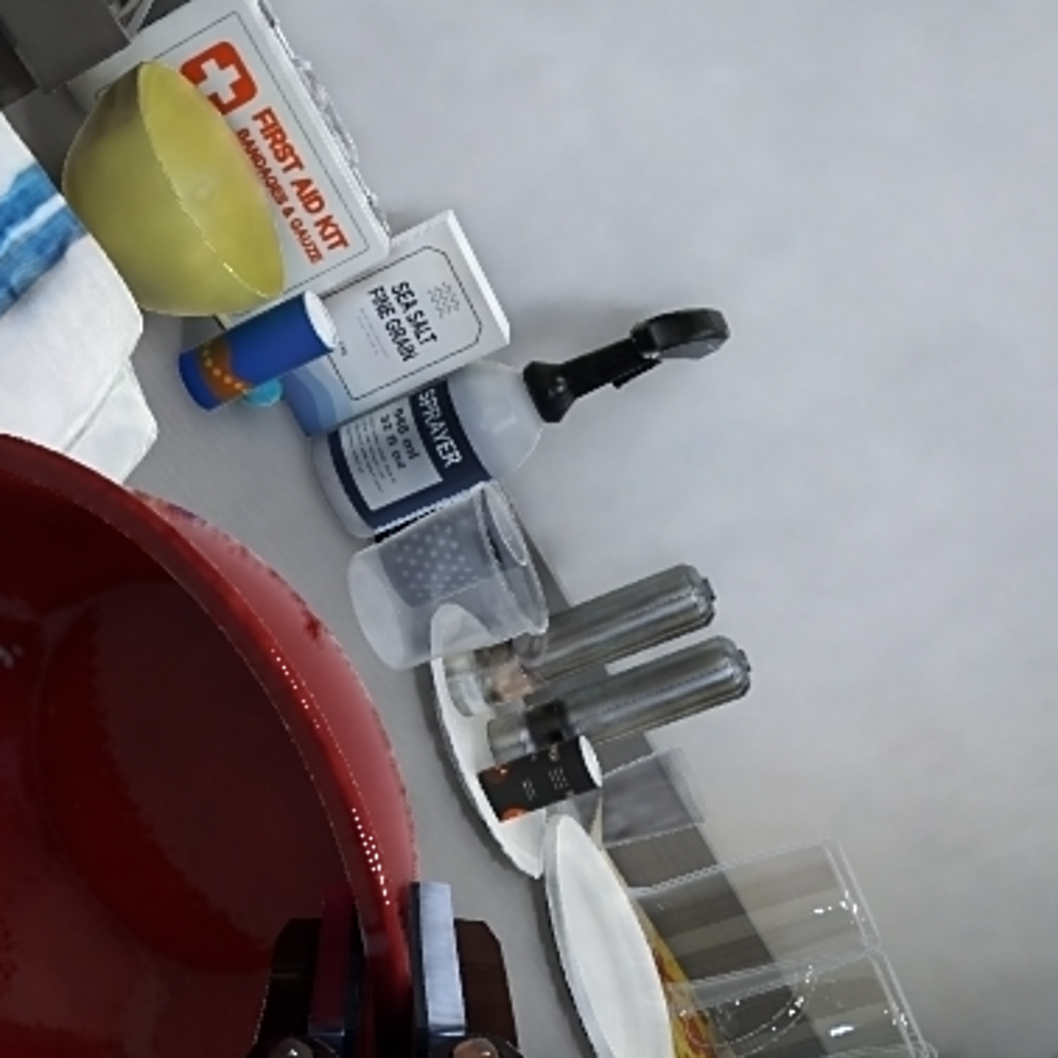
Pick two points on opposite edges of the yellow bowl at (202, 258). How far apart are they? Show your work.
True span ≈ 13.9 cm
Opposite edges: (101, 95), (248, 310)
Span in pixels = √((248 − 101)² + (310 − 95)²) = 260 px
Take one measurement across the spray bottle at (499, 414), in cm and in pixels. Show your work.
True span ≈ 31.5 cm
Opposite edges: (324, 495), (721, 312)
Span in pixels = √((721 − 324)² + (495 − 312)²) = 437 px
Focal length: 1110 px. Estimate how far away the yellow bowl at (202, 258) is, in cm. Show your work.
Distance = focal length × true span / span in pixels = 1110 × 13.9 / 260 = 59.3 cm
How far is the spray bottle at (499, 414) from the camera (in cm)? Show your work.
Distance = focal length × true span / span in pixels = 1110 × 31.5 / 437 = 80.0 cm
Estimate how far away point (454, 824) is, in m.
0.781
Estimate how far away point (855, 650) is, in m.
1.036
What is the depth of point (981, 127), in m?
0.802
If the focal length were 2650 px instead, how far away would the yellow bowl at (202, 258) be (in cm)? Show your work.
Distance = focal length × true span / span in pixels = 2650 × 13.9 / 260 = 141.7 cm
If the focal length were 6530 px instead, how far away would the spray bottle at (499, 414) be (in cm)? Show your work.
Distance = focal length × true span / span in pixels = 6530 × 31.5 / 437 = 470.7 cm
